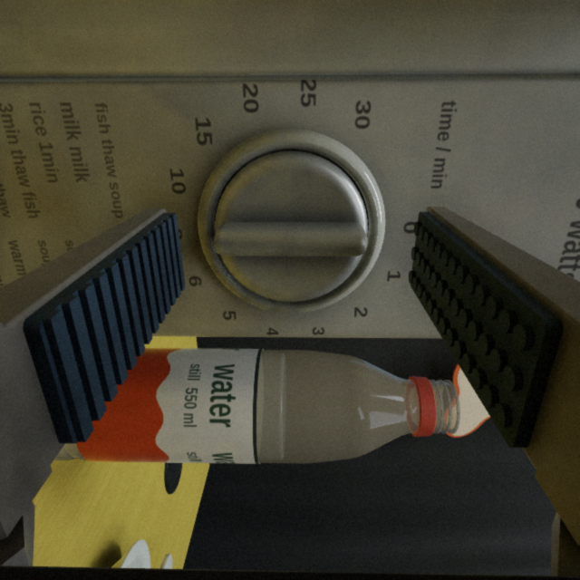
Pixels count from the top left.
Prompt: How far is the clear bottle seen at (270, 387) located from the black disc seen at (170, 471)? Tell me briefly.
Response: approx 303 mm

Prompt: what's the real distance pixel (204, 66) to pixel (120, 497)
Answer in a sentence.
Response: My estimate is 323 mm.

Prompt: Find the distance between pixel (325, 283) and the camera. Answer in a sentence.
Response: It's roughly 118 mm from the lens.

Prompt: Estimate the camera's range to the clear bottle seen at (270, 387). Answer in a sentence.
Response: That's 194 mm.

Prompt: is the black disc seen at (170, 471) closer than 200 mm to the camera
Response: Nope

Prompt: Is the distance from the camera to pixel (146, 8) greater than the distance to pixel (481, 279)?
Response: Yep

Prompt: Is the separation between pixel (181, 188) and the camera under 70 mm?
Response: Nope

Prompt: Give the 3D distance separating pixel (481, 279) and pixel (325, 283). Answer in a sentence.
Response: I get 59 mm.

